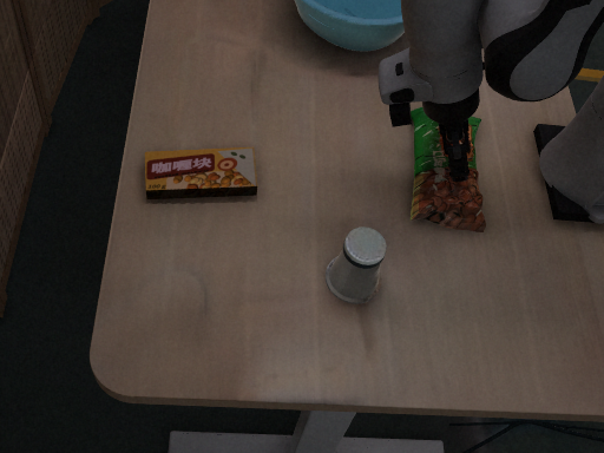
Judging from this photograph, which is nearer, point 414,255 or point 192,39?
point 414,255

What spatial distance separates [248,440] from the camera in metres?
1.503

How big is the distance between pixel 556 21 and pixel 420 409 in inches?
18.40

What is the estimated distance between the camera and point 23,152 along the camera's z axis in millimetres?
1707

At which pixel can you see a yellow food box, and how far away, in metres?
(182, 166), 1.001 metres

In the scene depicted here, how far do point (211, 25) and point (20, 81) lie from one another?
66.8 centimetres

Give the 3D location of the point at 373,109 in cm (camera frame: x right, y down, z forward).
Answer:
(11.2, -18.5, 113.9)

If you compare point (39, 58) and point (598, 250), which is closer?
point (598, 250)

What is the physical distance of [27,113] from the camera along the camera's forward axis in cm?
172.6

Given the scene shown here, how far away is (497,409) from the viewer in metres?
0.884

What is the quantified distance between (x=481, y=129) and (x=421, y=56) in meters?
0.321

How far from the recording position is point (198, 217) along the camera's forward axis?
98.5 centimetres

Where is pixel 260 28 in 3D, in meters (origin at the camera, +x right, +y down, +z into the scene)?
(-0.070, -0.330, 1.209)

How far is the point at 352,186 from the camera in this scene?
1.047 meters

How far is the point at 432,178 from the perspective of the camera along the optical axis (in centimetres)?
104.1

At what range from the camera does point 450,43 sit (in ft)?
2.706

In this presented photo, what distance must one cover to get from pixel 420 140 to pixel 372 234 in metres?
0.257

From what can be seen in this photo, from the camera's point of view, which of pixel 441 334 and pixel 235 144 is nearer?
pixel 441 334

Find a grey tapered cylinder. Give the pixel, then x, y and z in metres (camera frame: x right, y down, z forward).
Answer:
(353, 283), at (0.065, 0.072, 0.916)
